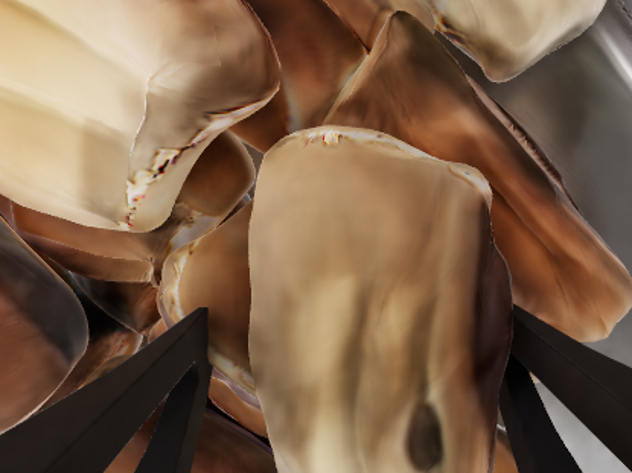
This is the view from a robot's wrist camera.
<question>Judging by depth only, is the bun at <340, 269> nearer to the viewer than the surface at <64, 298>? (Y/N)</question>
<answer>Y.</answer>
<question>Is the surface at <178, 120> nearer the camera than the surface at <428, 0>, or is it the reverse?</question>
<answer>The surface at <178, 120>.</answer>
<question>Checking: how far is the surface at <239, 230> from my camera right now? Use mm.</question>
<answer>122 mm.</answer>
<question>Taking depth into account, what's the distance between the surface at <178, 120> and the bun at <340, 269>? Use mm.</question>
<answer>47 mm.</answer>
<question>What distance is the surface at <166, 353> from the camera at? Use mm.</question>
<answer>88 mm.</answer>
<question>How far is it from the surface at <64, 298> over to the surface at <166, 353>? Use mm.</question>
<answer>74 mm.</answer>
<question>Range to the surface at <533, 203>? Use mm.</question>
<answer>104 mm.</answer>
<question>What's the depth of the surface at <463, 361> in this frame? Use mm.</question>
<answer>87 mm.</answer>
